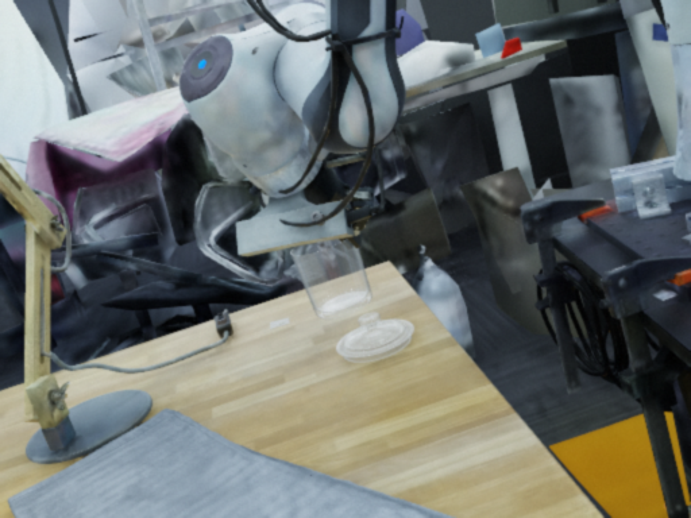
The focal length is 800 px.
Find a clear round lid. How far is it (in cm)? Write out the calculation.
Location: (378, 347)
Edges: (375, 312), (375, 360)
Span in the image = 360 - 312 = 48 px
Actual span: about 5.7 cm
Depth = focal length * actual span / span in the image = 800 * 5.7 / 48 = 95.0 cm
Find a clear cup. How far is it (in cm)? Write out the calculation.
Location: (321, 270)
Edges: (303, 286), (364, 266)
Span in the image = sqrt((364 - 303)^2 + (286 - 266)^2) = 64 px
Actual span: about 8.3 cm
Depth = focal length * actual span / span in the image = 800 * 8.3 / 64 = 103.8 cm
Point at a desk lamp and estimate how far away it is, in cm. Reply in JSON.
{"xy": [58, 433], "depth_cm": 87.9}
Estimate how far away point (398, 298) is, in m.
1.05
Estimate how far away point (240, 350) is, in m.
1.05
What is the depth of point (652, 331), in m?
0.72
